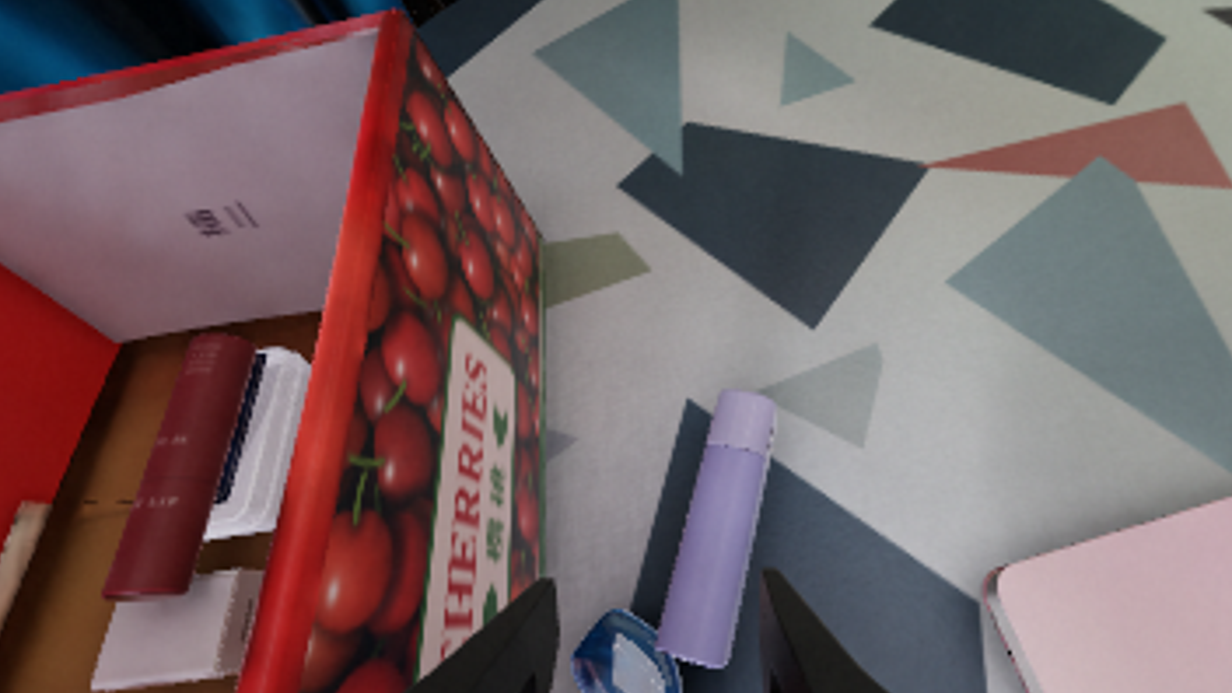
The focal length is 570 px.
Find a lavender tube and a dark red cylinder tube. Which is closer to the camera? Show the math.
Lavender tube: pixel (729, 505), depth ≈ 17.8 cm
Dark red cylinder tube: pixel (215, 372), depth ≈ 21.9 cm
Depths: 17.8 < 21.9
Closer to the camera: lavender tube
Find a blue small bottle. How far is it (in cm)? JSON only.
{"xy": [621, 652], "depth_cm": 18.0}
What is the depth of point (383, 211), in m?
0.14
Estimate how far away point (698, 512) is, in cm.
17.9
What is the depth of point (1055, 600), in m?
0.16
